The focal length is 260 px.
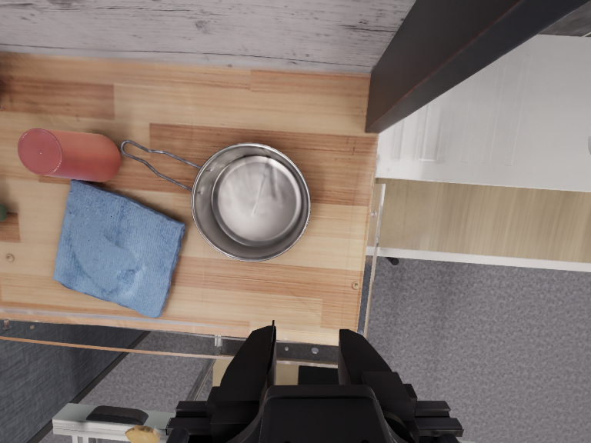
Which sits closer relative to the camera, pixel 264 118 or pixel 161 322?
pixel 264 118

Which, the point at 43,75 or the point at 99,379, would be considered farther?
the point at 99,379

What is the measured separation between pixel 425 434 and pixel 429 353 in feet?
3.264

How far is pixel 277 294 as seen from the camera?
0.252 m

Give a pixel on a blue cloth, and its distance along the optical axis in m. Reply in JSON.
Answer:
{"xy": [135, 268], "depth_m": 0.243}

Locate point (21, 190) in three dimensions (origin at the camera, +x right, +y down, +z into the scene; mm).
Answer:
(-257, -29, 245)

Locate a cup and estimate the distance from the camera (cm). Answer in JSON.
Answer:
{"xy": [97, 160], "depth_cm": 21.3}

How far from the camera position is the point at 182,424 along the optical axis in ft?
0.289

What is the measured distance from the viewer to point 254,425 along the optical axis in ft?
0.218

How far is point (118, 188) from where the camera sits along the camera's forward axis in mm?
241

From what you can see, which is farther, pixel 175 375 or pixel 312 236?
pixel 175 375

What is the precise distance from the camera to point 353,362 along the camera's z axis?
0.106 m

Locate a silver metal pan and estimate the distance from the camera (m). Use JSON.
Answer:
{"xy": [241, 201], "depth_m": 0.238}

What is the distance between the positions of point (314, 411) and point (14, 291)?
350 mm

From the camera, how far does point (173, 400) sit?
3.180 ft

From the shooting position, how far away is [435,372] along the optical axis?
91.5cm

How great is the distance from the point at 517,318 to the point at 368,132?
102.0 centimetres

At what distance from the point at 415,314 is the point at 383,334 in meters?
0.127

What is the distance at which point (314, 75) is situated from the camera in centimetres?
22.0

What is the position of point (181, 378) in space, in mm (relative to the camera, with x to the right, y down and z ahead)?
(-417, 571, 953)
